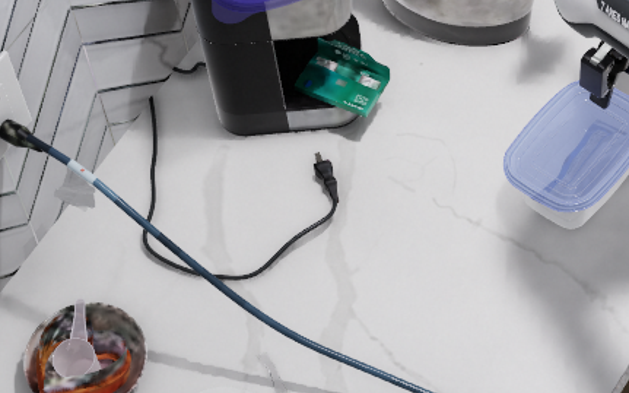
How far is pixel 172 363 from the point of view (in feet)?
7.932

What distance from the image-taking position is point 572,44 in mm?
2591

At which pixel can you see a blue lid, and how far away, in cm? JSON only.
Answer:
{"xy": [534, 151], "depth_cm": 242.9}

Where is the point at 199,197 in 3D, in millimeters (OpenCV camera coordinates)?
(-128, 2, 2530)

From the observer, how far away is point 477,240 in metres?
2.461

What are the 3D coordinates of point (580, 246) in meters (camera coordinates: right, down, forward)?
(0.283, 0.053, 2.443)

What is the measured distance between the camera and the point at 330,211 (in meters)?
2.482

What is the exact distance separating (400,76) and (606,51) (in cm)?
35.3

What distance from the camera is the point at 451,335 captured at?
2.400 metres

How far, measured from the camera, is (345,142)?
255.0 centimetres

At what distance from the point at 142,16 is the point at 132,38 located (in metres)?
0.027

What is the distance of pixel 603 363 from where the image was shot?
7.752 ft

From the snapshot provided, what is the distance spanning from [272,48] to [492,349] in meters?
0.395

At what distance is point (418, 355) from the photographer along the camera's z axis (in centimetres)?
239.1
